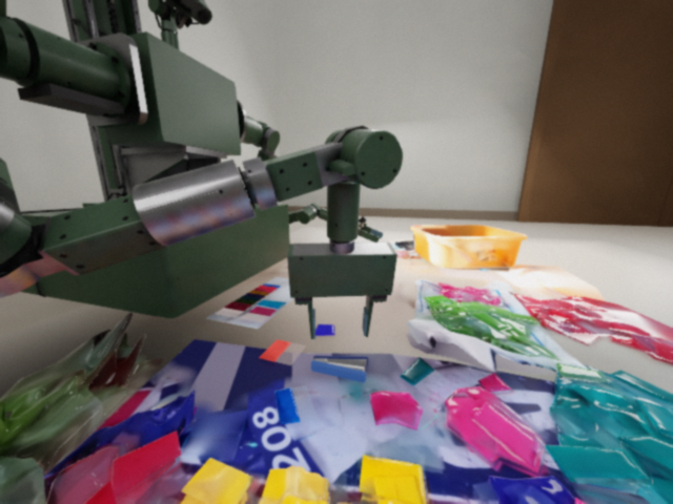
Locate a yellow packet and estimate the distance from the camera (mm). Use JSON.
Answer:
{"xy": [380, 470], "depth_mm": 277}

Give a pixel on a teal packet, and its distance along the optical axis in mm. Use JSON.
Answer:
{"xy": [660, 450], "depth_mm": 279}

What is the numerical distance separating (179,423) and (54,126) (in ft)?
4.914

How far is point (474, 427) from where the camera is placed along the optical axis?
32.8 cm

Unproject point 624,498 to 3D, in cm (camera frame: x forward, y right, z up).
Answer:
(26.2, 29.0, -24.9)

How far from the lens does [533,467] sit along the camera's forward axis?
0.939ft

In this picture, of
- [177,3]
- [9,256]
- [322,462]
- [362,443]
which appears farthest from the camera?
[177,3]

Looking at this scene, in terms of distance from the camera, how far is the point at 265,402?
0.378 metres

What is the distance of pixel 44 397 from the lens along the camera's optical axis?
0.351 meters

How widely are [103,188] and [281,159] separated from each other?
820mm

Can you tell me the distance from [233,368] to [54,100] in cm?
54.8

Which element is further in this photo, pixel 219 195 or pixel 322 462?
pixel 322 462

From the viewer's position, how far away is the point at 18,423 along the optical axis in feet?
1.036

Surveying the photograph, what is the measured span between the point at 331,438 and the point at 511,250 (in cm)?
97.7

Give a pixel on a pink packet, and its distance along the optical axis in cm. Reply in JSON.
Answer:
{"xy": [407, 415], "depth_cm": 34.5}

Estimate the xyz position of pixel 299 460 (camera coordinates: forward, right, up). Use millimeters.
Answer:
(298, -43, -239)

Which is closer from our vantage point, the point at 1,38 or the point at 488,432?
the point at 488,432

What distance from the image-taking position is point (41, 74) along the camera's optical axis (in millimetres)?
407

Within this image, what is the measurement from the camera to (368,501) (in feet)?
0.834

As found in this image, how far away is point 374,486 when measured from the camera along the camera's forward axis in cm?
26.2
